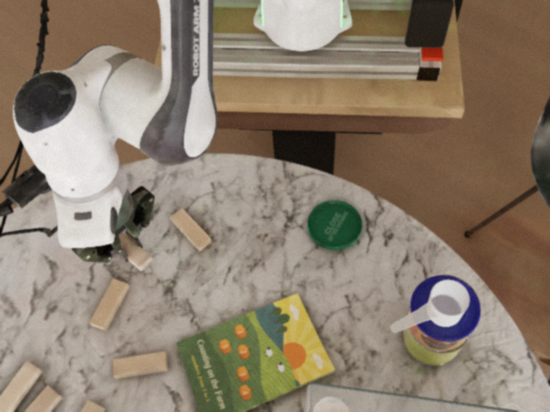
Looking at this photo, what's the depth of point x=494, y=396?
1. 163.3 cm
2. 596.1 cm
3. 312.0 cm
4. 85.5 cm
4.
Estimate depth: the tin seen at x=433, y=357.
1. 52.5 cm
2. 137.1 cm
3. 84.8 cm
3.
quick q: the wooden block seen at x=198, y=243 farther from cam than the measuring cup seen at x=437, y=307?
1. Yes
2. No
1.
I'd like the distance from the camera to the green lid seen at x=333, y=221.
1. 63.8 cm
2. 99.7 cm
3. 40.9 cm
2.
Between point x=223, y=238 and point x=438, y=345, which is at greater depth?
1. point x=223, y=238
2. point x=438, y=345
1.
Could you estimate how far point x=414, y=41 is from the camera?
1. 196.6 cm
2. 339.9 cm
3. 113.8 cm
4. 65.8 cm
3.
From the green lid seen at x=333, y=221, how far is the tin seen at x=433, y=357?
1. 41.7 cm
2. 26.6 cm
2.
